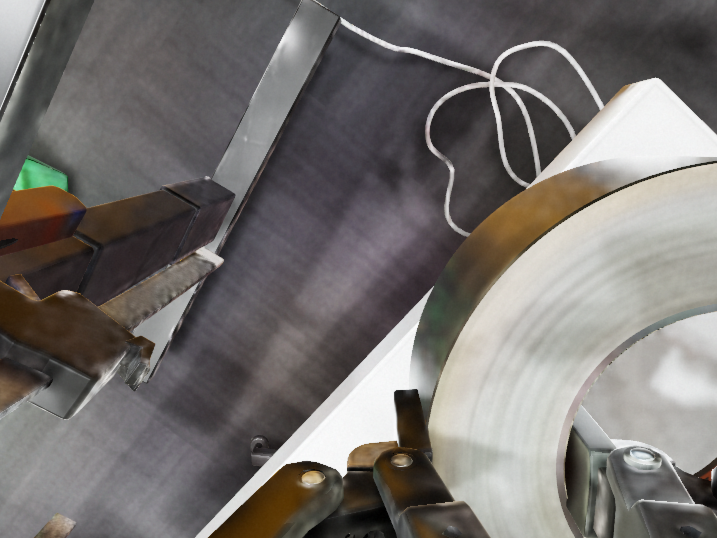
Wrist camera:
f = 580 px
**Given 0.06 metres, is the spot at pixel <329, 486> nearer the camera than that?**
No.

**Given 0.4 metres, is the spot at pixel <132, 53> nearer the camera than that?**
No.

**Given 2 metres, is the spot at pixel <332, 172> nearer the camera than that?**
Yes.

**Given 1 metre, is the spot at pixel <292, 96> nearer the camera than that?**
Yes.

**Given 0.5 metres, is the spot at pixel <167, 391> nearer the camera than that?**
No.

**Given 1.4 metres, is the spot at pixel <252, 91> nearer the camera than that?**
Yes.

